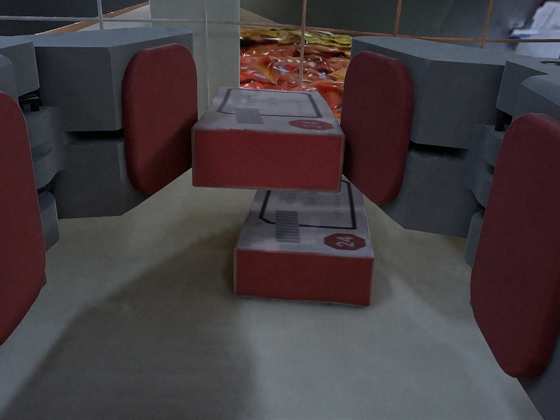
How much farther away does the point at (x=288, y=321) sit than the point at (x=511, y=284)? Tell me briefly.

2.5 in, approximately.

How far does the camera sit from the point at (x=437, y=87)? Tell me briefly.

About 3.8 in.

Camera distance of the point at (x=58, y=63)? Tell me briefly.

It's 3.7 in away.

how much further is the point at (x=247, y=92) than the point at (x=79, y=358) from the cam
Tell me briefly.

The point at (x=247, y=92) is 2.4 in farther back.

